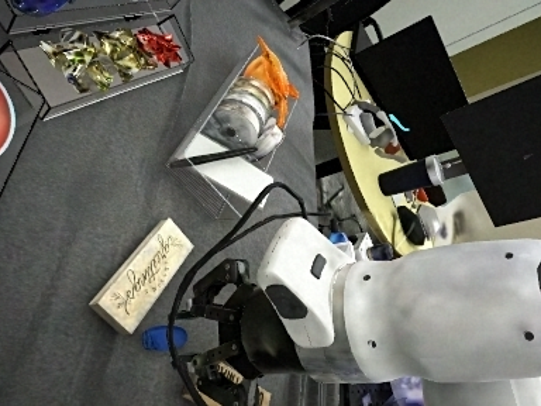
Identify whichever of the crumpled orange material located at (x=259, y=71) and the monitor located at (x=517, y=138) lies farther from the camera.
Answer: The monitor
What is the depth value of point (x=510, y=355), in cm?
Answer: 20.7 cm
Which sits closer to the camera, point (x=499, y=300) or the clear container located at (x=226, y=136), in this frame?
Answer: Point (x=499, y=300)
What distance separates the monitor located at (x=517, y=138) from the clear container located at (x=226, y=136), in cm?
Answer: 100.0 cm
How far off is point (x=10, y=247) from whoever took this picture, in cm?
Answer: 37.0 cm
